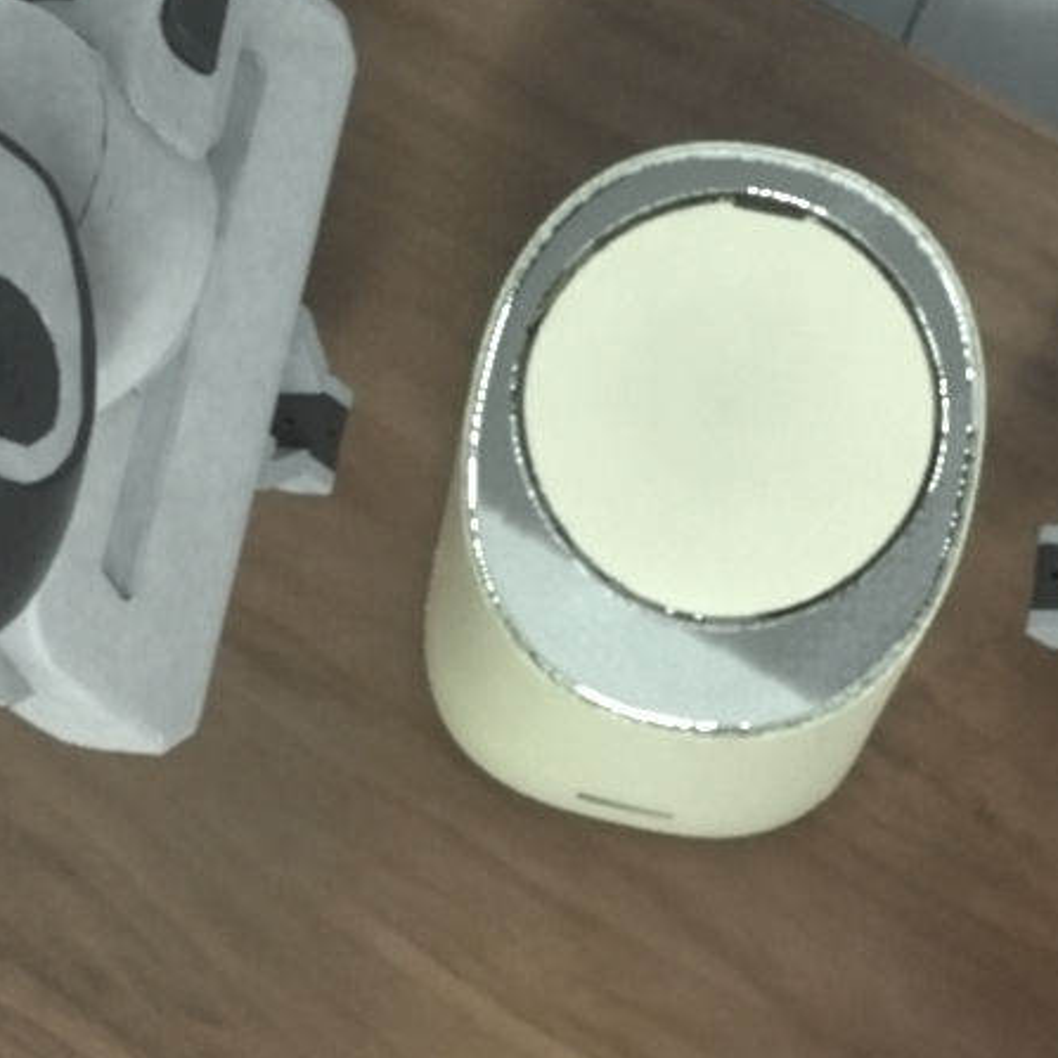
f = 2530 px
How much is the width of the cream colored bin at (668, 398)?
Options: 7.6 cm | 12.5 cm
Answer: 12.5 cm
